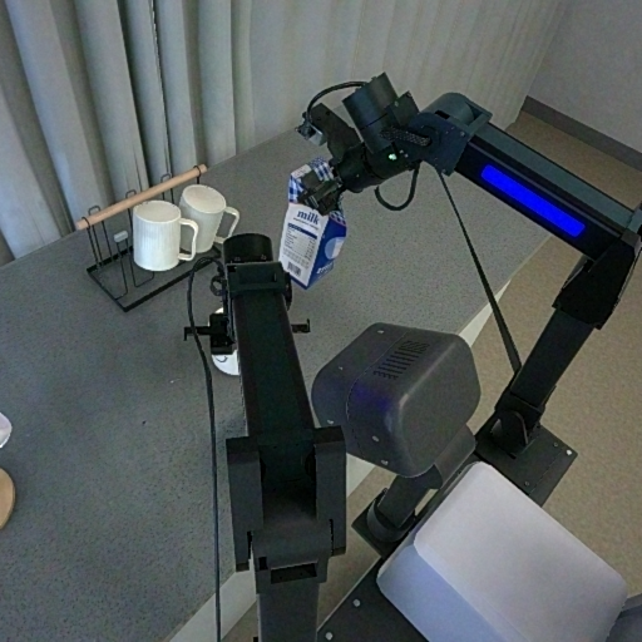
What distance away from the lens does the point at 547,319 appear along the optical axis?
2.26m

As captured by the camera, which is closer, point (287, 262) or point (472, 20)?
point (287, 262)

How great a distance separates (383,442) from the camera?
0.52 meters

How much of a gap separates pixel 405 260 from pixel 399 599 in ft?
2.23

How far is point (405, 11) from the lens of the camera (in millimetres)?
1603

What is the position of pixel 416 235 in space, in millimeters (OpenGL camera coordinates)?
(215, 193, -1212)

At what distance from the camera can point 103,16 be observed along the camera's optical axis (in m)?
0.91

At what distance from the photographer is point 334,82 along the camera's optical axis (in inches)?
61.44

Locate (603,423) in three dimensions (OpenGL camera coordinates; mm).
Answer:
(1037, -375, -1979)

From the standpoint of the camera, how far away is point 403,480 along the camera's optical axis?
0.65 m

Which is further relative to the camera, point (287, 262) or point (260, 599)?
point (287, 262)

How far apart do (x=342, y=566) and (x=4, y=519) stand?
1.06 m

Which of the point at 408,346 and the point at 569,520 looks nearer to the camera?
the point at 408,346

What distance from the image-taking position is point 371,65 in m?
1.64

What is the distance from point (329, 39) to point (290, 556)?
4.401 ft

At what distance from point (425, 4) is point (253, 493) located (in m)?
1.74

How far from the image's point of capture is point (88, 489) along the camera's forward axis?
0.79m
